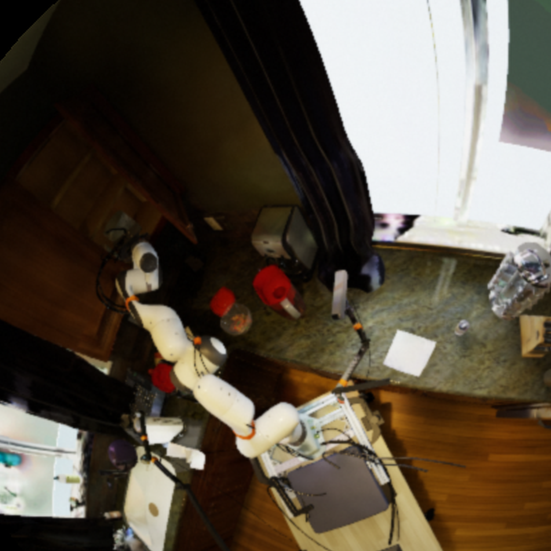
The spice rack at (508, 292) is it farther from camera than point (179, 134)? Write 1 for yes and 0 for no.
0
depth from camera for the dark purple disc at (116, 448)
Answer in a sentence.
The estimated depth of the dark purple disc at (116, 448) from the camera is 106.5 centimeters.
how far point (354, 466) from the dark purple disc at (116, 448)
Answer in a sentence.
The direct distance between point (354, 466) and the dark purple disc at (116, 448) works out to 125.9 centimeters.
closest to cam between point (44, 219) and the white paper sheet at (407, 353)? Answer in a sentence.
In the depth comparison of point (44, 219) and the white paper sheet at (407, 353), the closer one is point (44, 219).
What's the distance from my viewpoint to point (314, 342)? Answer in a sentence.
Measured from the camera, point (314, 342) is 115.7 centimeters away.
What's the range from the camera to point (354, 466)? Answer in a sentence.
The range from the camera to point (354, 466) is 86.0 centimeters.
